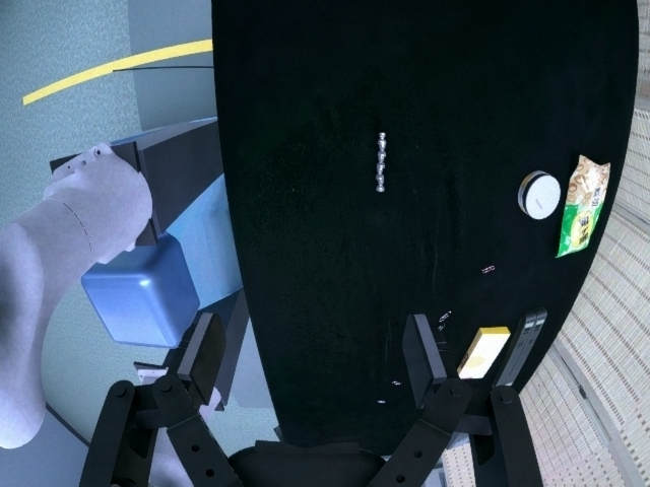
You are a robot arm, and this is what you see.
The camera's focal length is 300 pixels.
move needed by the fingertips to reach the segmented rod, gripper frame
right by 0.079 m, up by 0.004 m, forward by 0.280 m
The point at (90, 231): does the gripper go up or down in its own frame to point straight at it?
down
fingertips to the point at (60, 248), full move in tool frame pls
left by 0.274 m, down by 0.019 m, forward by 0.099 m
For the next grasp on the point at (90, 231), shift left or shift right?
left
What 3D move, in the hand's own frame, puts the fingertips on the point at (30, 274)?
left by 0.280 m, down by 0.022 m, forward by 0.052 m
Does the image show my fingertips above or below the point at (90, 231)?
below
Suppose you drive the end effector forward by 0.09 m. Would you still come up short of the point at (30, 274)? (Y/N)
N
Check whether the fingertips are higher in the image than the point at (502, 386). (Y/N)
Y
